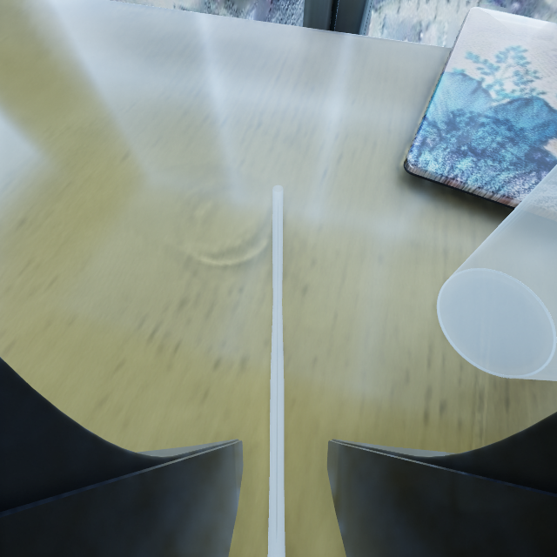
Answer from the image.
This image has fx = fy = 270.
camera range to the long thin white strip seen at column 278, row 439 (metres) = 0.117
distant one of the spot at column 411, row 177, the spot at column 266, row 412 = spot at column 411, row 177
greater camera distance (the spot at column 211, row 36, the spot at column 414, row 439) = spot at column 211, row 36
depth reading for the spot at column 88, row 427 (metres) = 0.124
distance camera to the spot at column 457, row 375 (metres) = 0.133
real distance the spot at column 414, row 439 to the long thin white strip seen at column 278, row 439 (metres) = 0.062
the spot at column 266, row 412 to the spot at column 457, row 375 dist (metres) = 0.095
